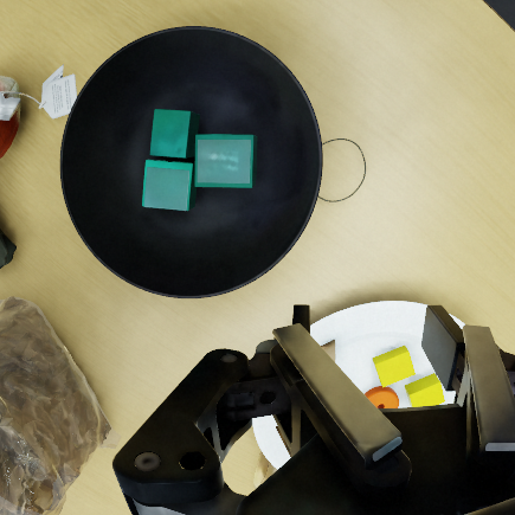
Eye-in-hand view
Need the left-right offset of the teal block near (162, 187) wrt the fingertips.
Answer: left by 125 millimetres
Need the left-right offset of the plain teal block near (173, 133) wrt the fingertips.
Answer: left by 114 millimetres
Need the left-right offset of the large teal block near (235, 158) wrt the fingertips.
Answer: left by 74 millimetres
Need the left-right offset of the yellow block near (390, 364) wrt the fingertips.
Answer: right by 47 millimetres
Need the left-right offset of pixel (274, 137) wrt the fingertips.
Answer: left by 49 millimetres
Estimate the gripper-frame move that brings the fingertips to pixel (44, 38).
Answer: left by 252 millimetres / up by 187 millimetres / forward by 132 millimetres
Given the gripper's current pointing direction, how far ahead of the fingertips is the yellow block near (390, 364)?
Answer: 127 millimetres
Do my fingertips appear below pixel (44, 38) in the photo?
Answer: yes
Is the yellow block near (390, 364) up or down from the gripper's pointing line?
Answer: down
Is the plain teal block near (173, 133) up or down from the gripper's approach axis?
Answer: up
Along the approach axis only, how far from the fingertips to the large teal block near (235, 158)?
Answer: 104 millimetres
